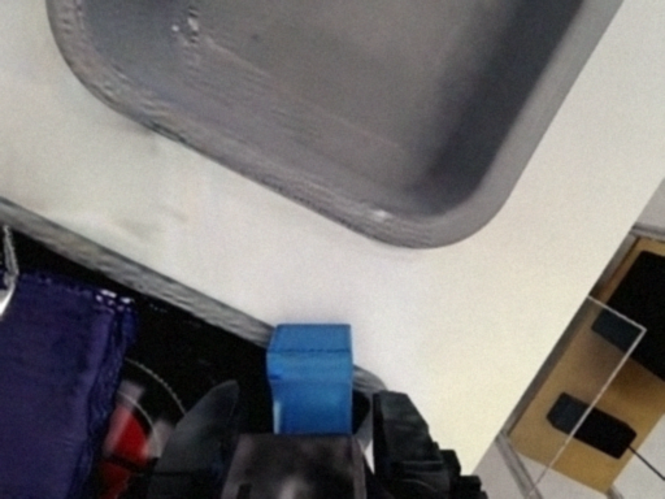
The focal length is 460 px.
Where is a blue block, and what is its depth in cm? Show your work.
Location: (324, 383)
Endpoints: (267, 378), (351, 378)
Apparent size = 351 - 267 = 84 px
True size ≈ 2.9 cm
Depth = focal length · true size / apparent size = 460 · 2.9 / 84 = 15.9 cm
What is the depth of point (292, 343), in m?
0.16
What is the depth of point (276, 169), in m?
0.17
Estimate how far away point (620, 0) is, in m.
0.16
